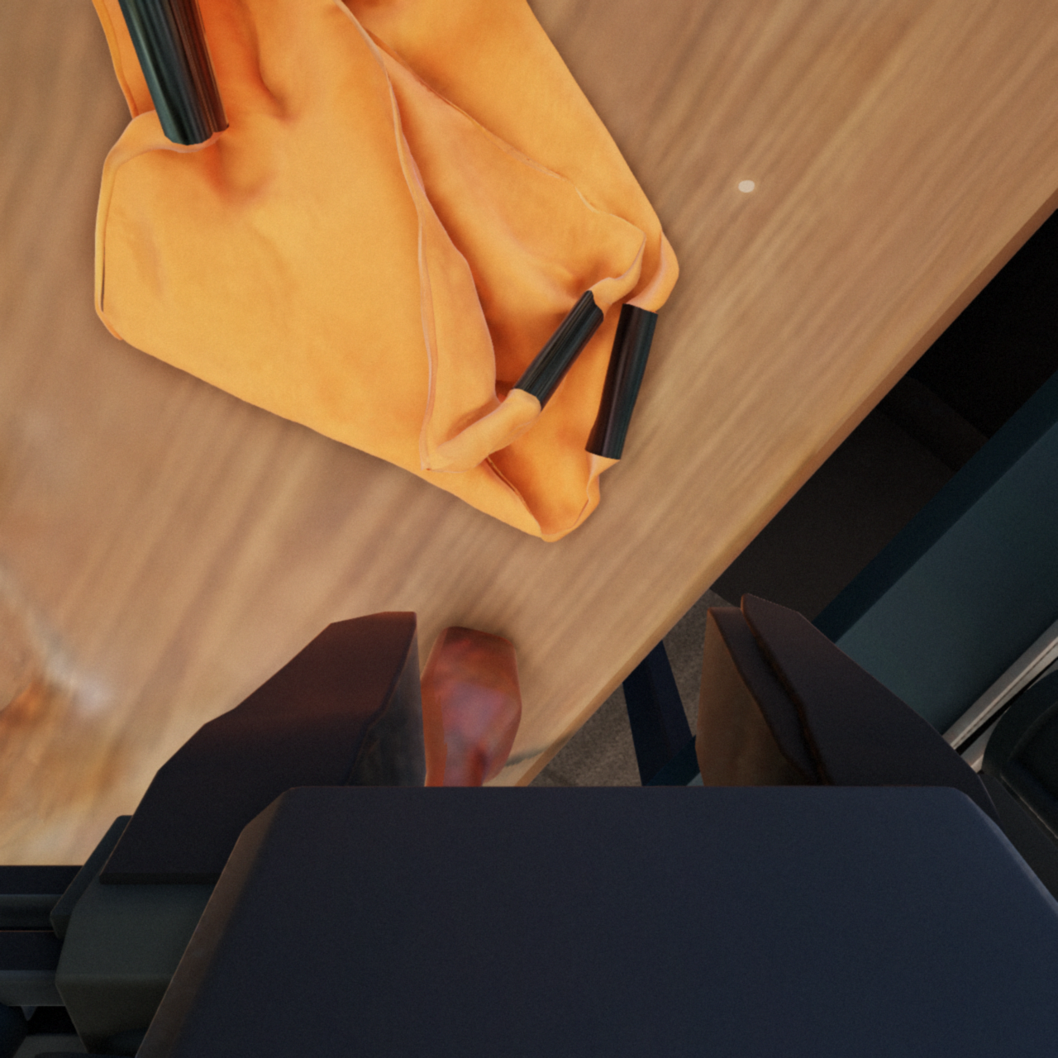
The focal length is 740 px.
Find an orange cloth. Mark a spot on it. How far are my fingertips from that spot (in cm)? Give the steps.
Where the fingertips would meet: pixel (558, 673), depth ≈ 9.9 cm
Orange cloth: pixel (463, 251), depth ≈ 21.3 cm
Ahead = object depth - fingertip depth = 21.3 - 9.9 = 11.4 cm
Right of the fingertips ≈ -2.3 cm
Down from the fingertips ≈ -9.9 cm
Distance = √(ahead² + right² + down²) = √(11.4² + (-2.3)² + (-9.9)²) = 15.3 cm
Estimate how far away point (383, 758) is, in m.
0.071
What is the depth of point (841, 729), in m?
0.065
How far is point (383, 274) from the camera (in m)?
0.217
